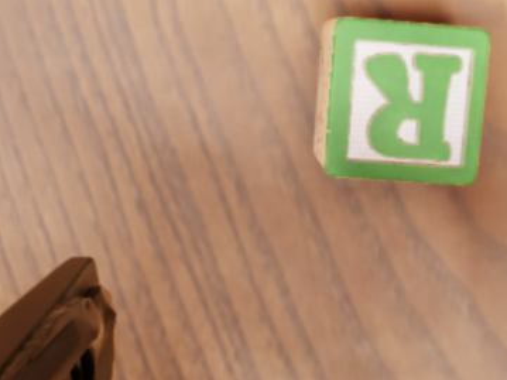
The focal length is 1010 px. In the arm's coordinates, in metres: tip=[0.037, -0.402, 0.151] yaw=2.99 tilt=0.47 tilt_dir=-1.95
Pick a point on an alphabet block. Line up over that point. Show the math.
Alphabet block: at (391, 72)
Going straight down, the gripper lands at: (314, 208)
Error right in the picture ≈ 0.013 m
Error up in the picture ≈ 0.030 m
Picture right, in the arm's axes = (cos(yaw), sin(yaw)) = (cos(2.99), sin(2.99)) = (-0.989, 0.151)
Picture up, in the arm's axes = (-sin(yaw), cos(yaw)) = (-0.151, -0.989)
Move = error right × picture right + error up × picture up = 0.013 × (-0.989, 0.151) + 0.030 × (-0.151, -0.989) = (-0.017, -0.028) m
Goal = tip + move = (0.037, -0.402) + (-0.017, -0.028) = (0.020, -0.430) m
Length of the move = √((-0.017)² + (-0.028)²) = 0.033 m
Already lined up (within 0.02 m)? 0.033 ≥ 0.02, so no
